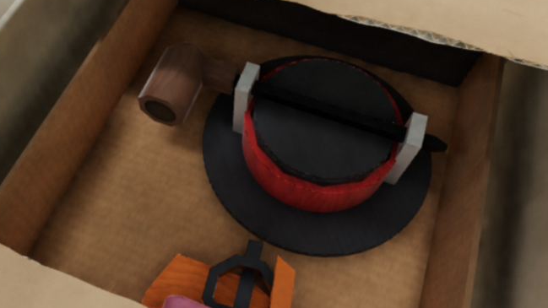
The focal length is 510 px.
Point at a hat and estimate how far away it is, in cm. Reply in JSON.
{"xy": [301, 185], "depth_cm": 24.0}
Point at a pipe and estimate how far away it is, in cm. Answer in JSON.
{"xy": [190, 62], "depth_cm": 25.4}
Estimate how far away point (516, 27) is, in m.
0.172
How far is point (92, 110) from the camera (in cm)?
27.2
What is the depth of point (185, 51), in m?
0.257
